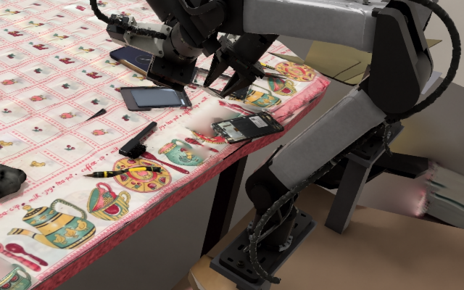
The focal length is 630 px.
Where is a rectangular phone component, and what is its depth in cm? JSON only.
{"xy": [149, 103], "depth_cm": 131.5}
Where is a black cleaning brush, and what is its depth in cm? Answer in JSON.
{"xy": [130, 151], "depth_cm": 115.7}
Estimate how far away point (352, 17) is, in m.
0.772
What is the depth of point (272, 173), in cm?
91.9
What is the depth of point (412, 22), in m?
0.803
